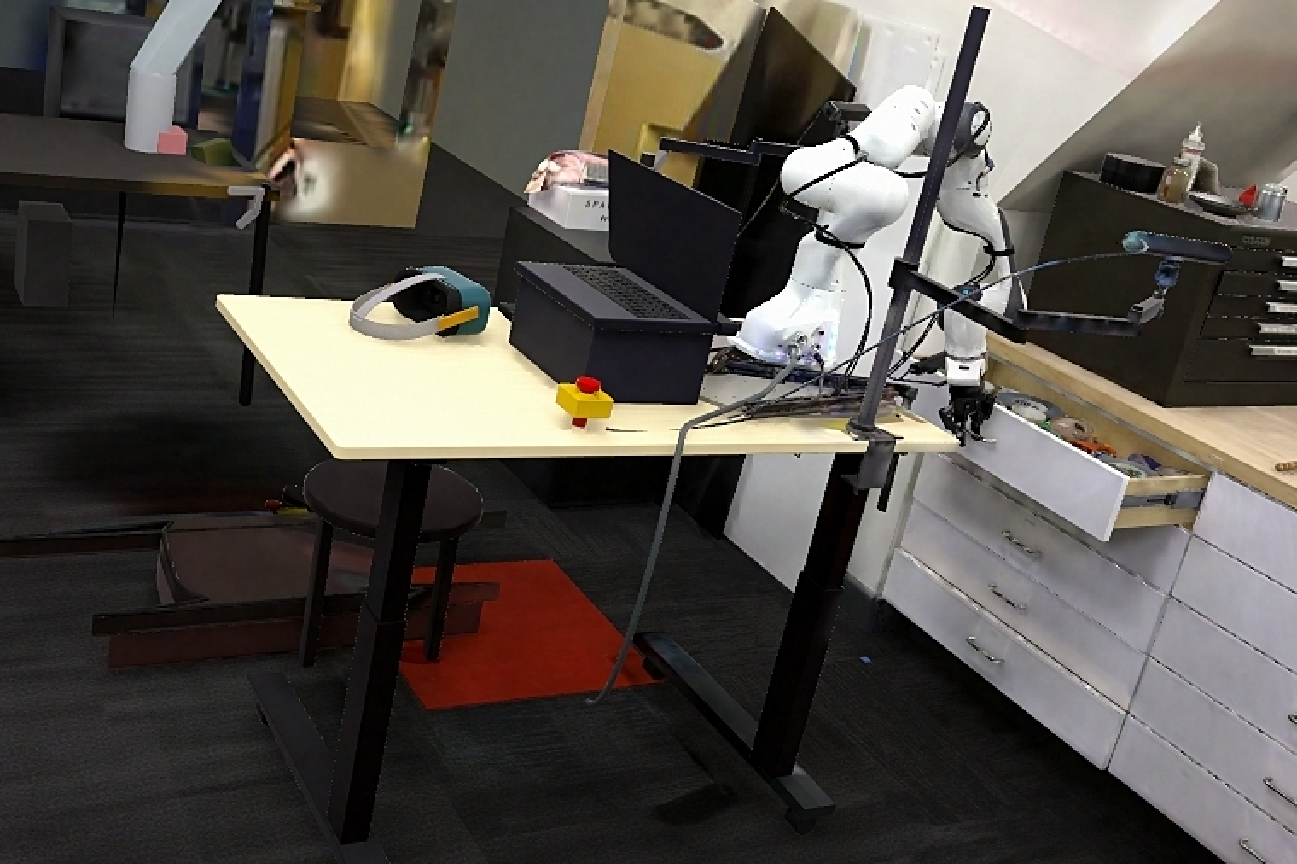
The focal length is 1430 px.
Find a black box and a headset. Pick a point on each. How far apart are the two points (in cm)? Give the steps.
Black box: at (622, 374), depth ≈ 242.2 cm
Headset: at (441, 297), depth ≈ 266.7 cm
Gap across the image ≈ 35.6 cm
Depth gap = 266.7 - 242.2 = 24.5 cm
Total distance = √(gap across the image² + depth gap²) = √(35.6² + 24.5²) = 43.2 cm
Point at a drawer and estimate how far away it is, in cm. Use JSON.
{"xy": [1183, 641], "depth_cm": 294.7}
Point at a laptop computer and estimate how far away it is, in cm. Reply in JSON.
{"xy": [686, 238], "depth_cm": 253.2}
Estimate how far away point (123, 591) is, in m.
3.310
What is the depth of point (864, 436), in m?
2.523
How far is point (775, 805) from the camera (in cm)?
297.2
